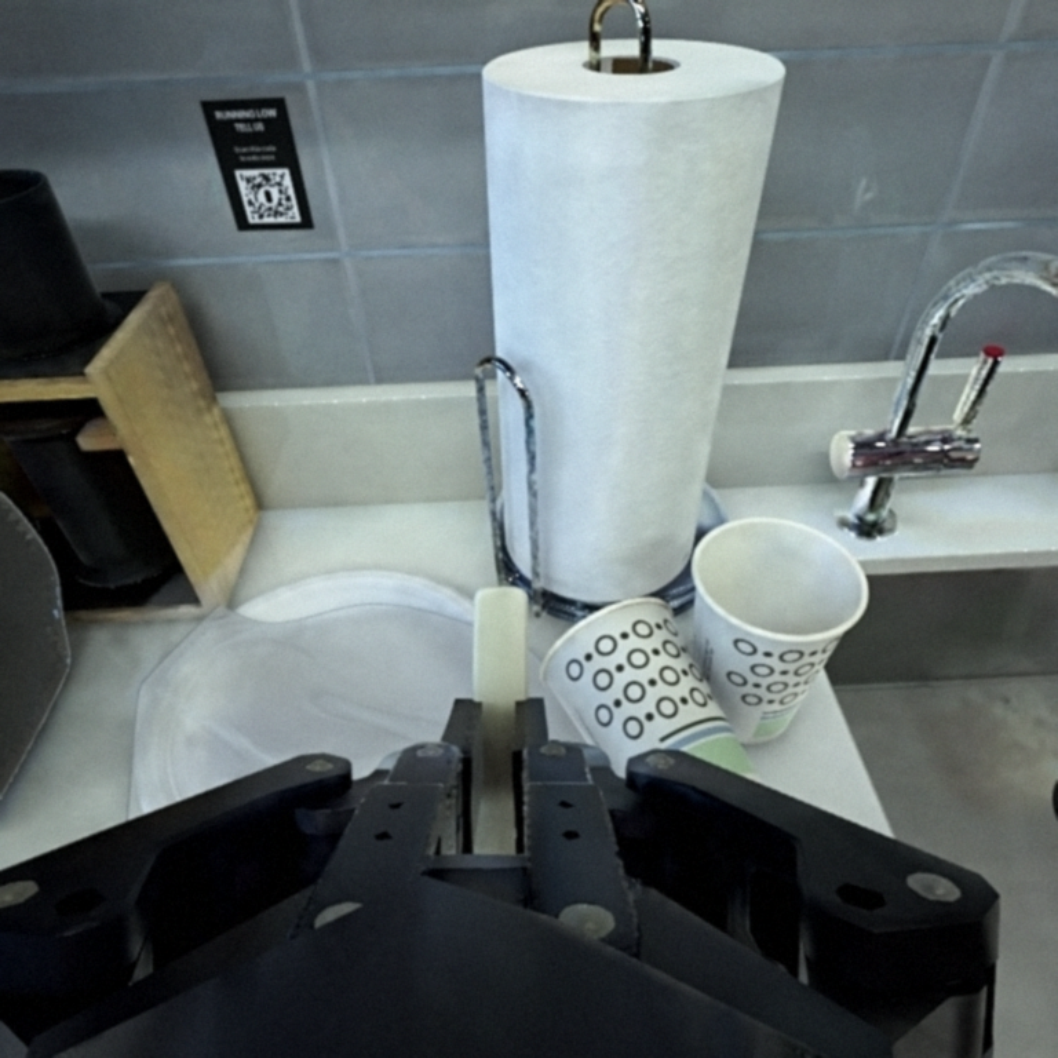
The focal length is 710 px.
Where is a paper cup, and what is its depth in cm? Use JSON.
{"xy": [751, 591], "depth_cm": 43.7}
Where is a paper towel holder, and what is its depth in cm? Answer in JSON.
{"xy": [515, 577], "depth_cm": 50.0}
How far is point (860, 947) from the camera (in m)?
0.081
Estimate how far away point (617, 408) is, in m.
0.363
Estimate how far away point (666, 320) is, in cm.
33.3
